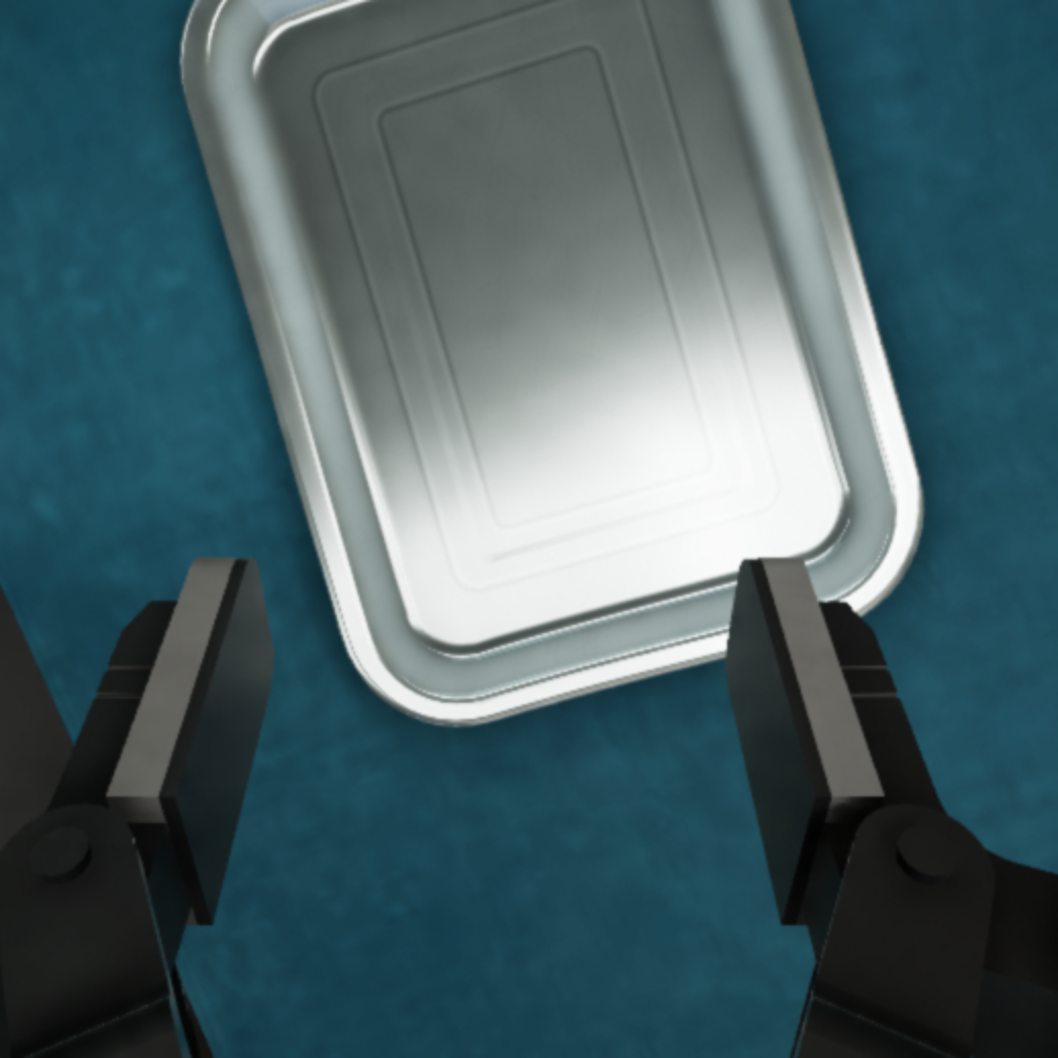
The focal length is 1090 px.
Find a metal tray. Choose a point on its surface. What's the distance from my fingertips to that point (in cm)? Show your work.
Where the fingertips would meet: pixel (498, 618), depth ≈ 13.9 cm
Metal tray: pixel (579, 115), depth ≈ 35.7 cm
Forward = object depth − fingertip depth = 35.7 − 13.9 = 21.8 cm
Right of the fingertips ≈ 2.4 cm
Down from the fingertips ≈ -13.5 cm
Straight-line distance = √(forward² + right² + down²) = √(21.8² + 2.4² + (-13.5)²) = 25.8 cm
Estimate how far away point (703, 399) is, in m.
0.36
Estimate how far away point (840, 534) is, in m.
0.36
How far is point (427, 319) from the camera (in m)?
0.36
